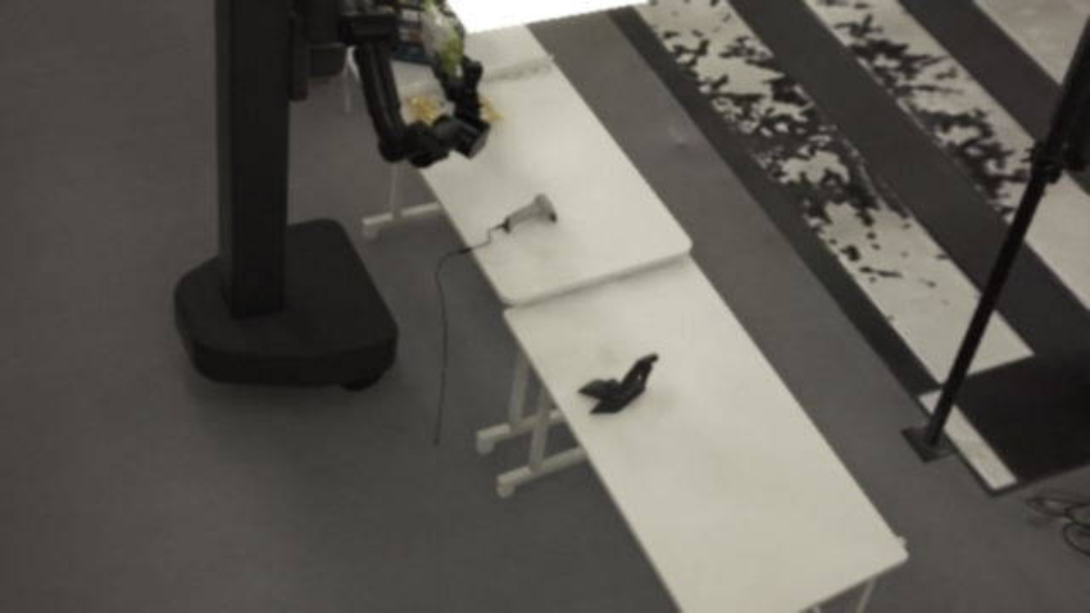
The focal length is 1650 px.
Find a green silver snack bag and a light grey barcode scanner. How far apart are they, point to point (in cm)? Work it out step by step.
Green silver snack bag: pixel (433, 38), depth ≈ 451.3 cm
Light grey barcode scanner: pixel (542, 205), depth ≈ 455.7 cm
Gap across the image ≈ 54.3 cm
Depth gap = 455.7 − 451.3 = 4.4 cm
Total distance = √(gap across the image² + depth gap²) = √(54.3² + 4.4²) = 54.5 cm
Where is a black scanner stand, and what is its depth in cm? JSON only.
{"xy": [615, 390], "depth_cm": 417.6}
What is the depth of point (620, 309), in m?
4.467
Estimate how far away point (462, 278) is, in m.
5.500
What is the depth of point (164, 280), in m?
5.332
